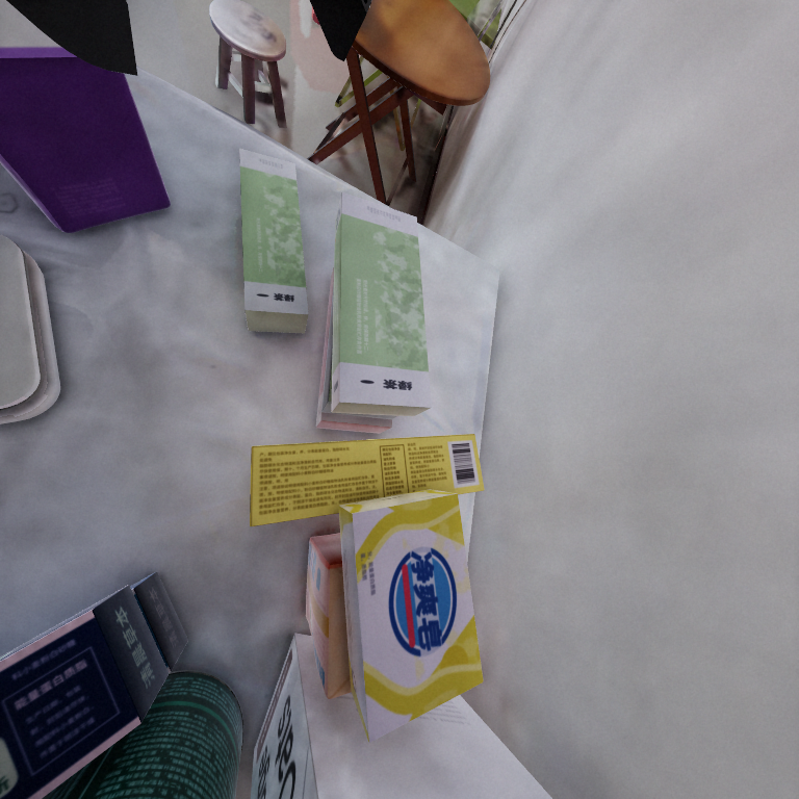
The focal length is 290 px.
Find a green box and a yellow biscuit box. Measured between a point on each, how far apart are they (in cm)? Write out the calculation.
Green box: pixel (377, 367), depth ≈ 21.2 cm
Yellow biscuit box: pixel (331, 481), depth ≈ 17.1 cm
Difference across the image ≈ 7.6 cm
Depth difference = 21.2 - 17.1 = 4.1 cm
Distance = √(difference across the image² + depth difference²) = √(7.6² + 4.1²) = 8.6 cm
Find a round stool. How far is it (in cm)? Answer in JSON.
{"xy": [246, 23], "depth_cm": 105.4}
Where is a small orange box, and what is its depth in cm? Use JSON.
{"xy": [331, 671], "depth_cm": 15.2}
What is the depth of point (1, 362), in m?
0.191
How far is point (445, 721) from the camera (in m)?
0.182
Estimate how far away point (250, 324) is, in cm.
27.5
